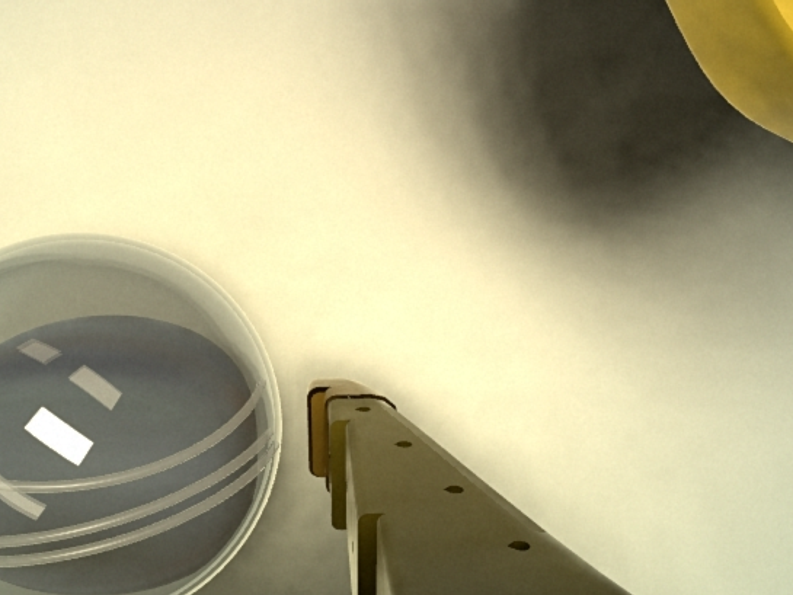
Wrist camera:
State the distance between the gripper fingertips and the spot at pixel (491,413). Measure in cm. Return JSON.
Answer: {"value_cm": 4.6}
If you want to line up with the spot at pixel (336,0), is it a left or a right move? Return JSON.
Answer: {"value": "right"}
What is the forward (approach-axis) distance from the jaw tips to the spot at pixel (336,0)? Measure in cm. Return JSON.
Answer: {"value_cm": 3.7}
